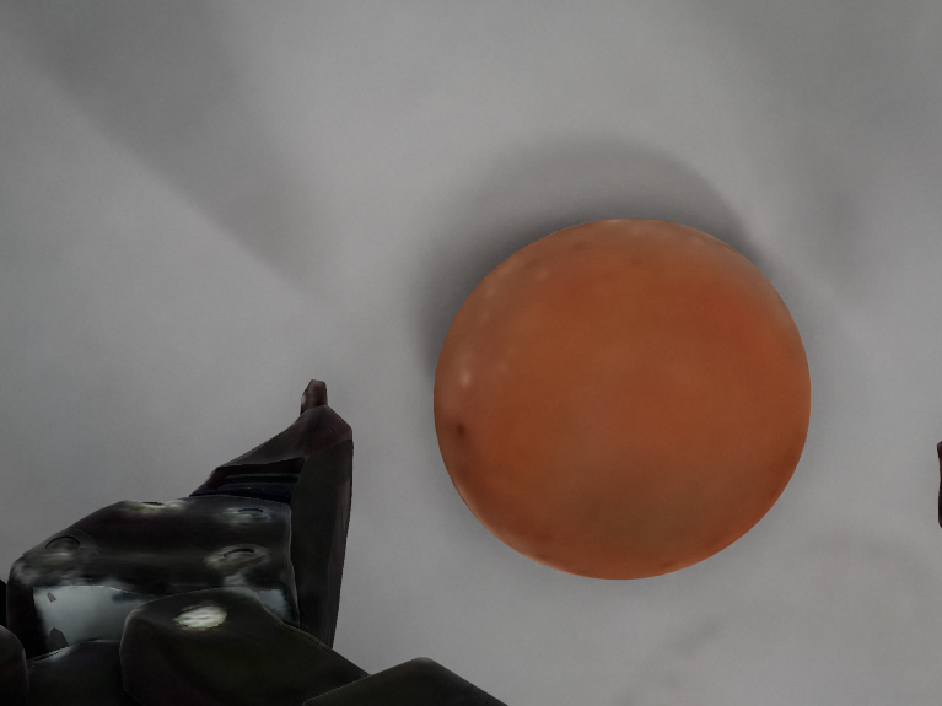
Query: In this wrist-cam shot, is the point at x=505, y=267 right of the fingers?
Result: no
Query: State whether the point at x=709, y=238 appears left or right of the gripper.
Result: right
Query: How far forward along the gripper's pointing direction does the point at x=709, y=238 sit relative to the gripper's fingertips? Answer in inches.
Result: 0.2 inches
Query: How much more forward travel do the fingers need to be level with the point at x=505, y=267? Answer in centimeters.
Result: 0.6 centimeters
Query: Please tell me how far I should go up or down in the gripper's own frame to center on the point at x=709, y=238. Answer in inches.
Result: up: 1.1 inches
